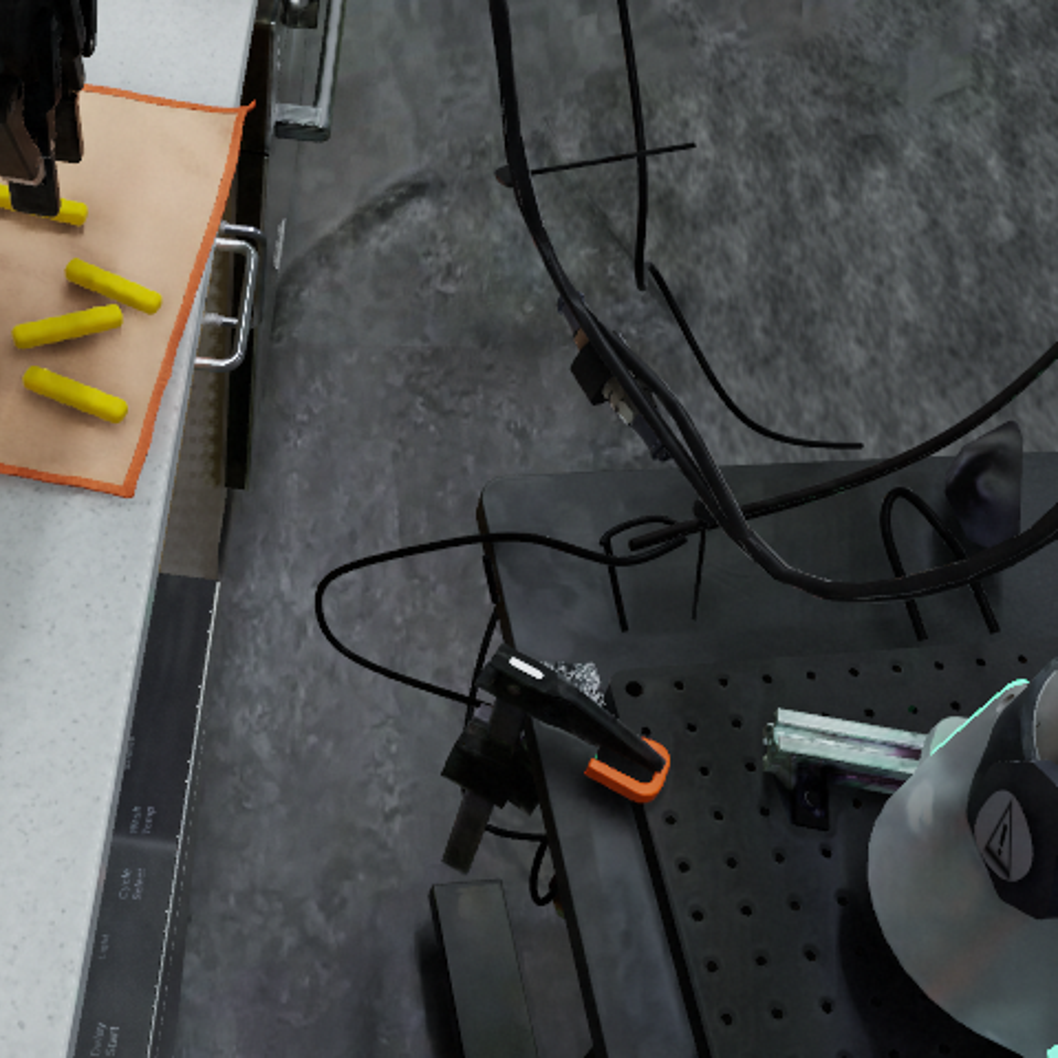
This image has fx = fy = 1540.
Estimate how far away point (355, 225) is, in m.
2.10
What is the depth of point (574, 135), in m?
2.26
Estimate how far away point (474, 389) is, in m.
1.95
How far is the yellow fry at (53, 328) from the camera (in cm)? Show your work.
Actual size: about 5.4 cm
Opposite edges: (13, 338), (120, 314)
Size in pixels = sqrt((120 - 13)^2 + (338 - 314)^2) = 110 px
Depth = focal length * actual size / size in pixels = 1540 * 5.4 / 110 = 75.6 cm
